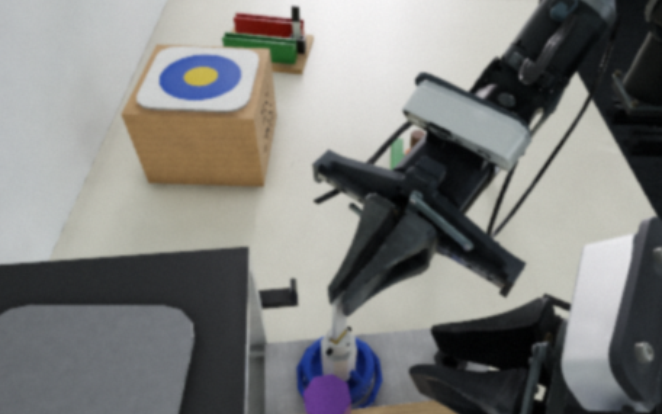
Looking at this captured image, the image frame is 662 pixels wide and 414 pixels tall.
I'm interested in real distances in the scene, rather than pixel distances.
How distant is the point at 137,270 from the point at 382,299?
0.260 meters

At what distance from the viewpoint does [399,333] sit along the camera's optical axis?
42.1 cm

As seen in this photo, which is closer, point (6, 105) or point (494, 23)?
point (6, 105)

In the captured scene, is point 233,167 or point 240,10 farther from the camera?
point 240,10

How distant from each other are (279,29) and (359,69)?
0.144 m

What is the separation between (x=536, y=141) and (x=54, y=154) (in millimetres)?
596

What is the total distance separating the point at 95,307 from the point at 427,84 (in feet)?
0.797

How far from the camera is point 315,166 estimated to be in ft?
1.216

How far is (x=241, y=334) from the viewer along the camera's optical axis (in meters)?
0.300

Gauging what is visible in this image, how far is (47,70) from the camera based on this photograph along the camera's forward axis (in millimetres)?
553

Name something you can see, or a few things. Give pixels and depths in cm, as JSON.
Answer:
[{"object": "card box", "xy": [221, 153], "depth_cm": 58.3}]

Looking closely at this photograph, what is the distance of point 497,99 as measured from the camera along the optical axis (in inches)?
14.93

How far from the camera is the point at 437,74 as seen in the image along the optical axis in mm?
786

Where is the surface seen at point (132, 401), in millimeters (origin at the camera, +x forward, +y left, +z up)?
(271, 105, -104)

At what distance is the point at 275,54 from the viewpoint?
2.551ft

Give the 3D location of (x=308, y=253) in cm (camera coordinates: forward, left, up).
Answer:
(55.4, 2.4, -5.2)

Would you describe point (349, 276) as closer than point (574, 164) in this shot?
Yes

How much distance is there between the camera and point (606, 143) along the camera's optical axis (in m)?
0.677
